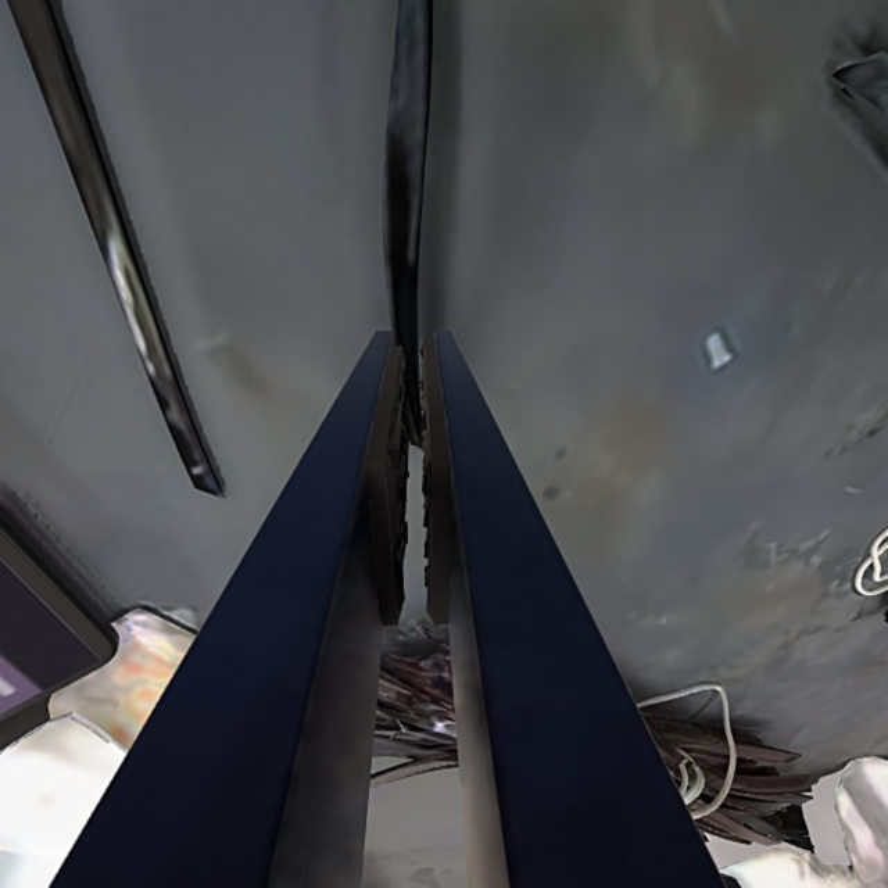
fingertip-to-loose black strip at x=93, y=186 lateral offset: 6.4 cm left
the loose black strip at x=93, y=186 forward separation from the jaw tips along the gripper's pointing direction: 1.7 cm
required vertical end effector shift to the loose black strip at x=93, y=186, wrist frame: 3.9 cm up
